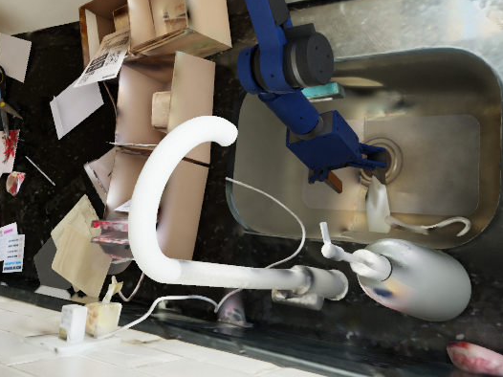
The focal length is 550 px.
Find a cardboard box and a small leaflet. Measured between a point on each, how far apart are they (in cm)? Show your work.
Cardboard box: at (196, 38), depth: about 95.2 cm
Small leaflet: at (15, 264), depth: about 123.4 cm
Offset in the image plane: about 61.8 cm
Depth offset = 123.4 - 95.2 = 28.2 cm
Straight-line distance = sqrt(offset in the image plane^2 + depth offset^2) = sqrt(61.8^2 + 28.2^2) = 67.9 cm
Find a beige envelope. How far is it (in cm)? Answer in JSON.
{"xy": [73, 269], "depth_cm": 111.8}
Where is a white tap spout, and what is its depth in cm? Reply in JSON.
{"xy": [168, 154], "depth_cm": 51.8}
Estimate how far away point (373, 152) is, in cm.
86.3
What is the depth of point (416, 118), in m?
0.975
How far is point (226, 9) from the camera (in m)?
1.021
